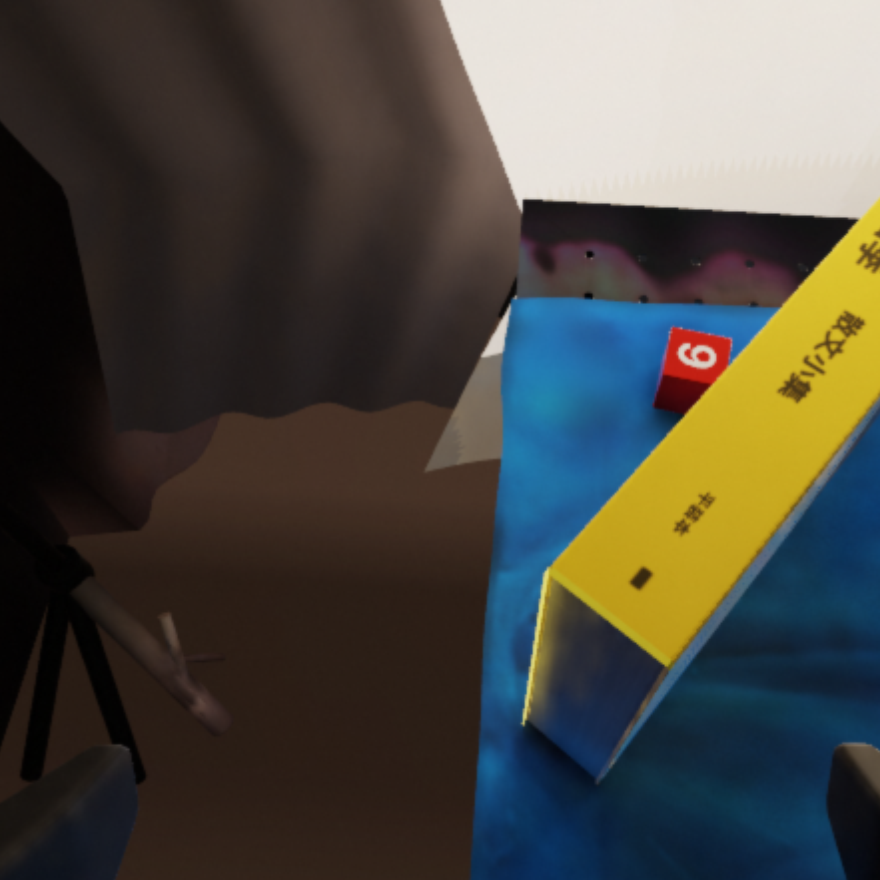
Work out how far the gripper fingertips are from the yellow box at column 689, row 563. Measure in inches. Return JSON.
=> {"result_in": 4.9}
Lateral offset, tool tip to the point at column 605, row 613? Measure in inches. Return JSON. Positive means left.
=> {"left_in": -1.1}
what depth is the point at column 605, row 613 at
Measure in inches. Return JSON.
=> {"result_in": 8.6}
